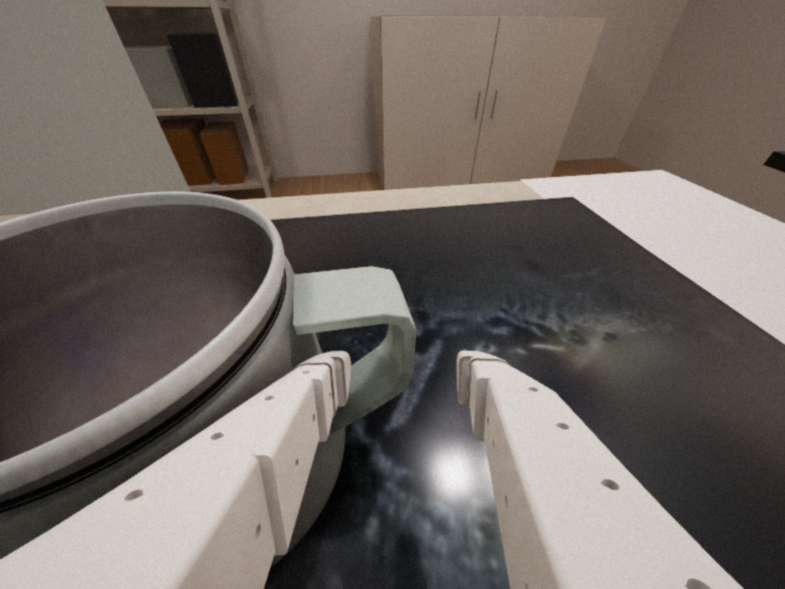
- end-effector offset to pixel 306,522 (centimetres; use signs: + is left and up and forward): [3.2, -6.5, 0.8]
- remaining fingertip advance to pixel 406,252 (centimetres): 17.4
- pixel 406,252 offset above or below gripper aim (wrist camera) (centimetres; use signs: + is up): 0.3
- fingertips → pixel 708,241 (centimetres): 32.7
- TCP lateral offset to pixel 406,252 (centimetres; use signs: + is left): -0.9
